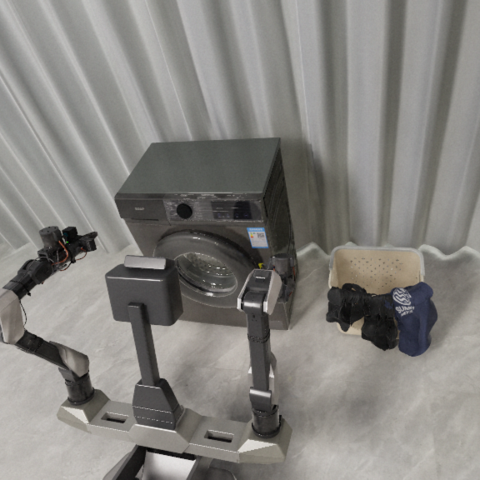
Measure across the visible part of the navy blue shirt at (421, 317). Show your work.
True size ≈ 16.1 cm
Edge pixels: (397, 323), (437, 314)
Size in pixels = sqrt((437 - 397)^2 + (323 - 314)^2) = 41 px
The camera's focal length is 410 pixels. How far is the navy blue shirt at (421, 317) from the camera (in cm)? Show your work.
Distance from the camera = focal length * true size / size in pixels = 410 * 16.1 / 41 = 161.0 cm
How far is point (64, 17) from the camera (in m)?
1.63
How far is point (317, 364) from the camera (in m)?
1.86
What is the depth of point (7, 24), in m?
1.73
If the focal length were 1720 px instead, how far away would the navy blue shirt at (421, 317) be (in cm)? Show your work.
Distance from the camera = focal length * true size / size in pixels = 1720 * 16.1 / 41 = 675.4 cm
